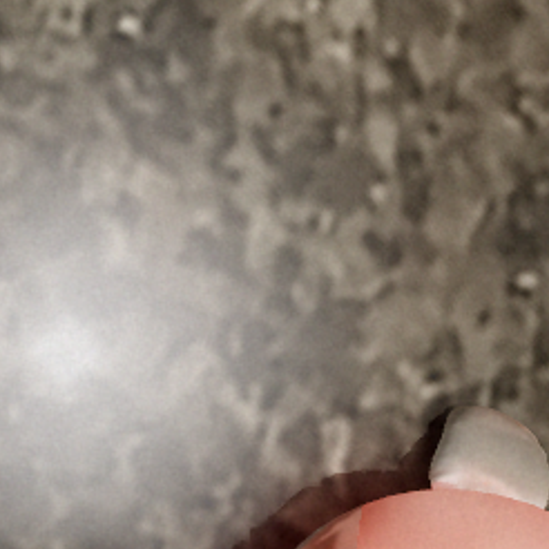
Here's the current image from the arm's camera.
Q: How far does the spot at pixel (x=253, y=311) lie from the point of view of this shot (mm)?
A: 238 millimetres
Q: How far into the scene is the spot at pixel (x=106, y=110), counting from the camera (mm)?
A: 233 millimetres
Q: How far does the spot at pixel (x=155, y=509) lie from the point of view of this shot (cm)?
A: 23.0 centimetres
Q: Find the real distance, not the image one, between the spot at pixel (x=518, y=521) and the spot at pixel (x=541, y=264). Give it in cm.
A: 8.0 centimetres
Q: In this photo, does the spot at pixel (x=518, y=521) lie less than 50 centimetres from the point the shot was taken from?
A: yes
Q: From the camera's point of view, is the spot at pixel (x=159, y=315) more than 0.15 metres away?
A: yes
